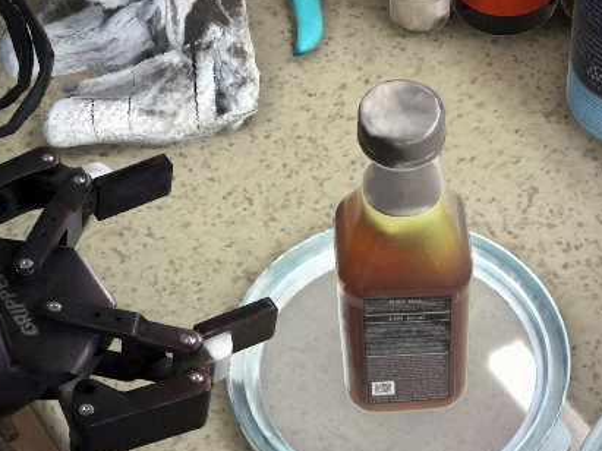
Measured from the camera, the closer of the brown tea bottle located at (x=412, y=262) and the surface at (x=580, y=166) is the brown tea bottle located at (x=412, y=262).
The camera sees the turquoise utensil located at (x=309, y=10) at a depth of 111.3 cm.
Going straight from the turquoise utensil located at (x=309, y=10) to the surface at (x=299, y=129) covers 8.9 cm.
